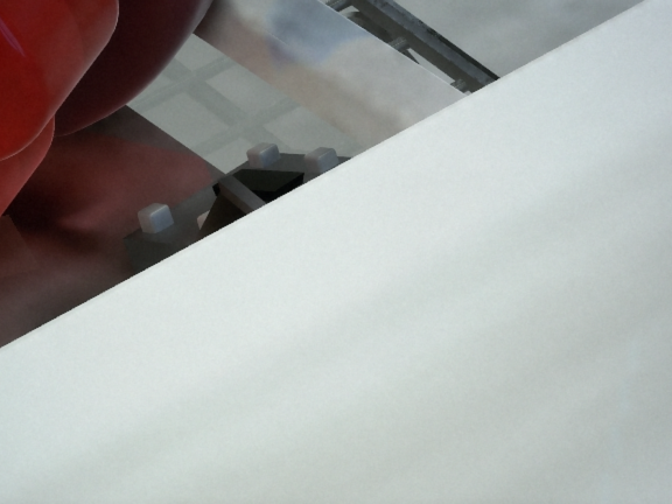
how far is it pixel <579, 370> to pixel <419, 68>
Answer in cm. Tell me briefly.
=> That's roughly 31.9 centimetres.
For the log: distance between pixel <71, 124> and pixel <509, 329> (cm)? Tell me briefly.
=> Estimated: 35.0 centimetres.
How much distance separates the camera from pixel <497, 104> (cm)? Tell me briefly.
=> 30.9 centimetres, roughly.
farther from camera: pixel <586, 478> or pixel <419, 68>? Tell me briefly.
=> Pixel <419, 68> is more distant.
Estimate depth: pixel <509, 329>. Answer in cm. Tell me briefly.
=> Maybe 28.8 centimetres.
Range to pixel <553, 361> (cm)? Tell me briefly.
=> Approximately 28.5 centimetres.
